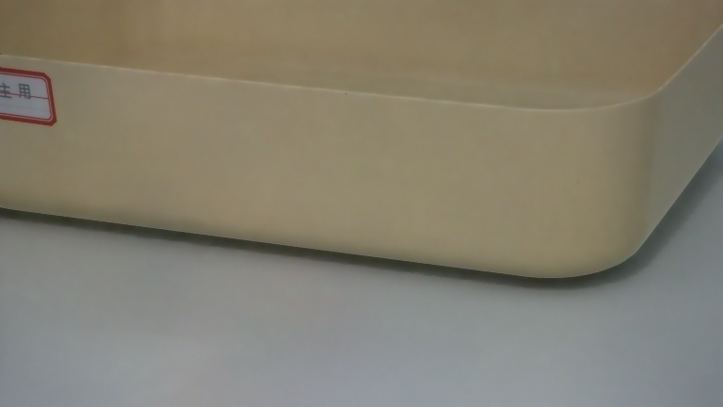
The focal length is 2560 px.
Q: Along the viewing direction, how far away is the spot at [113, 387], in m?
A: 1.020
Q: Tell me the distance from the viewpoint to the spot at [557, 273]. (in m)
A: 1.098
Q: In three-dimensional space, how far apart are the spot at [703, 90] and the spot at [9, 122], in m?
A: 0.318
Q: how about the spot at [717, 246], is it farther than 0.5m from the camera
(yes/no)
A: Yes.
Q: Need depth of the spot at [286, 258] from the camera. (in m)
A: 1.145
